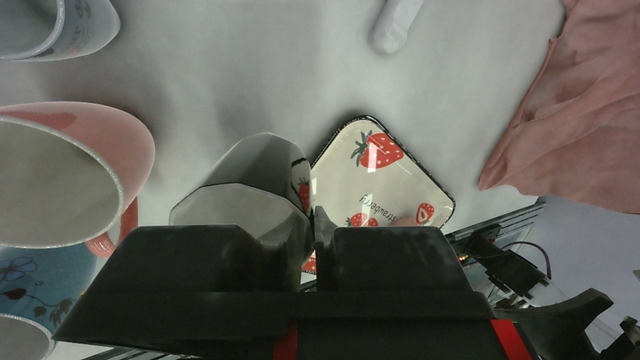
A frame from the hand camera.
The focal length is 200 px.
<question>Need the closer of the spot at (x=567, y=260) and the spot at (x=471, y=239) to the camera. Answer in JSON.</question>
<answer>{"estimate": "spot at (x=471, y=239)"}</answer>
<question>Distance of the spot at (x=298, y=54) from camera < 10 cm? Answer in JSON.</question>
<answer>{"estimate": false}</answer>
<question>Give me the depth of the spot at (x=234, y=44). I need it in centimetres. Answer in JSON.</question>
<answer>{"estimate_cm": 19.5}</answer>
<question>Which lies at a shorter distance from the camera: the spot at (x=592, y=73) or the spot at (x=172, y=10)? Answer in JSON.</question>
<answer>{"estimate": "spot at (x=172, y=10)"}</answer>
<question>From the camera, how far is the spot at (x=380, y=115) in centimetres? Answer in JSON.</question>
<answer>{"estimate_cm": 28.7}</answer>
